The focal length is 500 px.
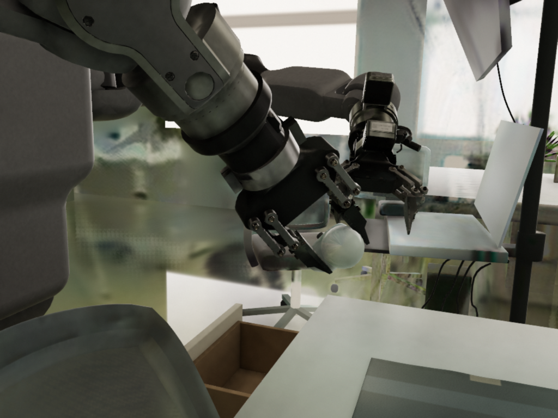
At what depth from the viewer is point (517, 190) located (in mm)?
988

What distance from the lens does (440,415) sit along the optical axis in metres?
0.656

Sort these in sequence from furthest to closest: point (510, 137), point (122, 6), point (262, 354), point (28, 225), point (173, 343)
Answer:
1. point (510, 137)
2. point (262, 354)
3. point (28, 225)
4. point (173, 343)
5. point (122, 6)

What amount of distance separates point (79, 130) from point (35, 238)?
6.23 inches

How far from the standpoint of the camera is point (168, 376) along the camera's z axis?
59.3 cm

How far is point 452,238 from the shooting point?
1102mm

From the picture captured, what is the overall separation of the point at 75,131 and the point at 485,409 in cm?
66.8

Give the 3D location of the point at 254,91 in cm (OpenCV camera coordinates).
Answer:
(-1.6, -7.6, 32.6)

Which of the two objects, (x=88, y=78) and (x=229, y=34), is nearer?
(x=229, y=34)

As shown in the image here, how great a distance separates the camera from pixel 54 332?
0.494 meters

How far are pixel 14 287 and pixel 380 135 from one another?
0.511 m

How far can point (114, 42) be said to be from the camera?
24.4cm

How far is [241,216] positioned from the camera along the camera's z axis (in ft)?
1.297

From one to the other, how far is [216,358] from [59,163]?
19.87 inches

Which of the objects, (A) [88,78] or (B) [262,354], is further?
(B) [262,354]

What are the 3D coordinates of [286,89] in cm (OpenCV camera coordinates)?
(1.3, -21.6, 91.0)

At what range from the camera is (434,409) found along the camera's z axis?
2.200 ft

